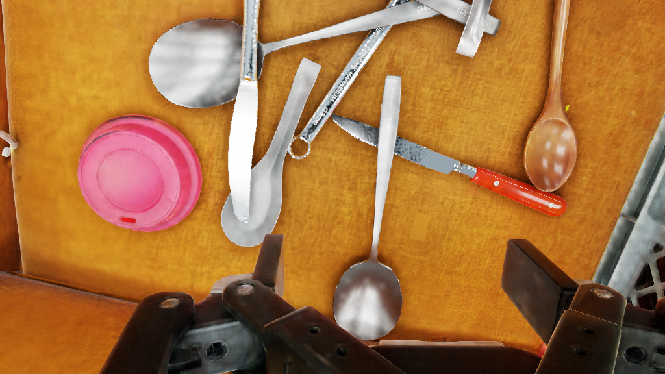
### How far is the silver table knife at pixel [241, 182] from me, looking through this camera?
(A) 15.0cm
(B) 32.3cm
(B)

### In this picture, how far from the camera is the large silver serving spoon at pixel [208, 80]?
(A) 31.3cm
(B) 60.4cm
(A)

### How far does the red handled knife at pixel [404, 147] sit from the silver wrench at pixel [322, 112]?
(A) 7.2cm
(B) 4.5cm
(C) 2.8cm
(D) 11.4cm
(A)

